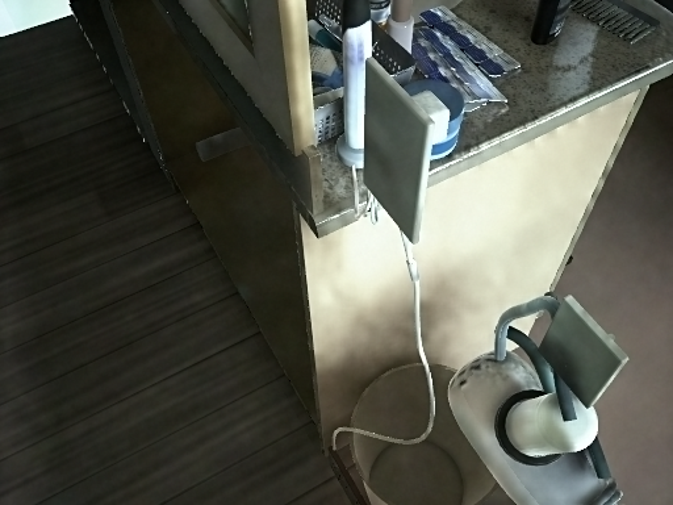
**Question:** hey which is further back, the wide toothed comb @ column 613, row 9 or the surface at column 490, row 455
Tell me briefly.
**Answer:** the wide toothed comb @ column 613, row 9

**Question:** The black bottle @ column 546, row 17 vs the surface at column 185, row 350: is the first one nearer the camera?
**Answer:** yes

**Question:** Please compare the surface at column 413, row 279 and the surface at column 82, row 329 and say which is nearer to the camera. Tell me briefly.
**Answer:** Closer: the surface at column 413, row 279

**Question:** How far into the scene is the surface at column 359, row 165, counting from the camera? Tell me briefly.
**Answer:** 68.5 cm from the camera.

